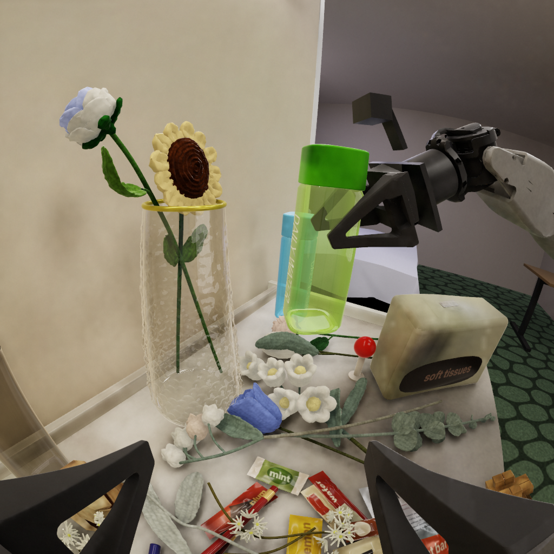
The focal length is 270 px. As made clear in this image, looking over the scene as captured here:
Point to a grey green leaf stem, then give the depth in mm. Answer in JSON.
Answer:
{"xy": [192, 487], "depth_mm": 189}

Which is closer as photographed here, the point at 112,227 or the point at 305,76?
the point at 112,227

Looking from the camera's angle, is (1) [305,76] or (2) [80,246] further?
(1) [305,76]

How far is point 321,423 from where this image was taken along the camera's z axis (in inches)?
11.27

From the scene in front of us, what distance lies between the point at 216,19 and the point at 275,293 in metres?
0.538

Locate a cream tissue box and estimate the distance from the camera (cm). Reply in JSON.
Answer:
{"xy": [404, 364], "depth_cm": 29.5}

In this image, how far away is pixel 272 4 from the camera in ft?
1.100

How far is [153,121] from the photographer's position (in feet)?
0.835

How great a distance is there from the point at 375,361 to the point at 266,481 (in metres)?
0.233

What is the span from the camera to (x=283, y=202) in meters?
0.594

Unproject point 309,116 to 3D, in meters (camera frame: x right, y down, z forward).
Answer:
(0.083, -0.407, 0.601)

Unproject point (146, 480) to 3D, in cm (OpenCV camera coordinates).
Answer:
(-5.3, 8.3, 7.9)

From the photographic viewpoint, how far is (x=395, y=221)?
217mm

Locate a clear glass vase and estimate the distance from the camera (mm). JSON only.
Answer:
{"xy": [189, 330], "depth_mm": 222}

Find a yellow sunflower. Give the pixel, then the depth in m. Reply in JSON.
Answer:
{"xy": [188, 179], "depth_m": 0.201}

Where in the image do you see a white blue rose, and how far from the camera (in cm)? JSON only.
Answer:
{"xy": [85, 126], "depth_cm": 12.5}

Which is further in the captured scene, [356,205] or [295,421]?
[295,421]

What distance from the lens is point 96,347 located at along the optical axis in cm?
26.0

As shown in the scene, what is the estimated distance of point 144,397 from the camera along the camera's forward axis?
293 mm

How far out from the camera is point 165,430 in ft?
0.827

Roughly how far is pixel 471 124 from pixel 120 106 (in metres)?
0.347

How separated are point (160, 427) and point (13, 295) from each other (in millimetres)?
209
